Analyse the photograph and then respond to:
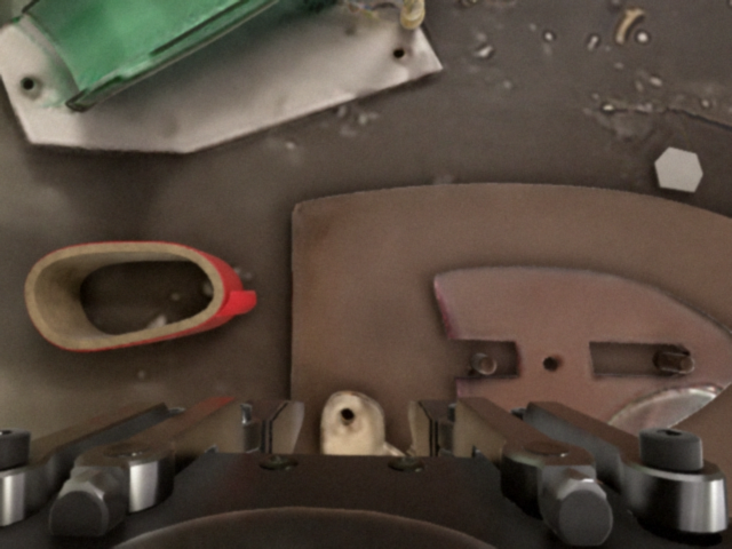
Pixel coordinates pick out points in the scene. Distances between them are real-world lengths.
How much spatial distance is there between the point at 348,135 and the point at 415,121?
29 mm

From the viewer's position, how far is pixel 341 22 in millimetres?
192

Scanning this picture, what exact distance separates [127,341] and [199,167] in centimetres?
7.6

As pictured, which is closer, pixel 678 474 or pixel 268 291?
pixel 678 474

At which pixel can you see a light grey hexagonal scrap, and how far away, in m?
(684, 168), 0.187 m

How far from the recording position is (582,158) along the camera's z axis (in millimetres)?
190

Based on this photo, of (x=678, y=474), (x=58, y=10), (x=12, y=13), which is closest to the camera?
(x=678, y=474)

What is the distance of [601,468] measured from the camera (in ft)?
0.200

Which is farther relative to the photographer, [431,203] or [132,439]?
[431,203]

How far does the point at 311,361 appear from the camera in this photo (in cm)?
17.6

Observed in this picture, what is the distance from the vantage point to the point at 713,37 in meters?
0.194

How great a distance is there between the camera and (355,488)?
0.061m

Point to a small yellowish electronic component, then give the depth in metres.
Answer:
[411, 15], 0.169 metres

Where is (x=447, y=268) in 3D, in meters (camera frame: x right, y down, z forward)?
(0.032, -0.002, 0.179)

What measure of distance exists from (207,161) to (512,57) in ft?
0.448

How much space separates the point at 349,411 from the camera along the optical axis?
0.174 m

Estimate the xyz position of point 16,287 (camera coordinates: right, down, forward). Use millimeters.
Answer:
(-143, 5, 185)

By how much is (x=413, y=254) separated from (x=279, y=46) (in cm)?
10.5

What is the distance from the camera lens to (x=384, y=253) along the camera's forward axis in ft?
0.588
